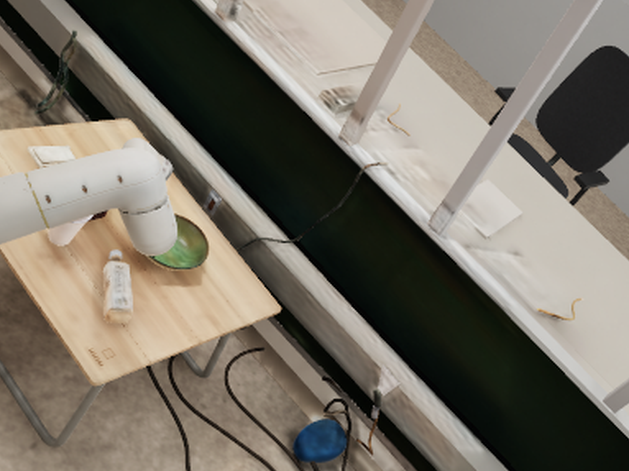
What distance is the water bottle @ (112, 309) from the camera at? Measure in m. Roughly is fine. -> 1.8 m
How far from the camera would you say the spot at pixel (378, 343) is? Measure in m. Roughly is fine. -> 2.3 m
does the spot at pixel (18, 145) sit closer to the lens than the spot at pixel (117, 194) does -> No
Along the viewing direction, how far away is the spot at pixel (250, 261)? Measure in m. Roughly is fine. -> 2.4 m
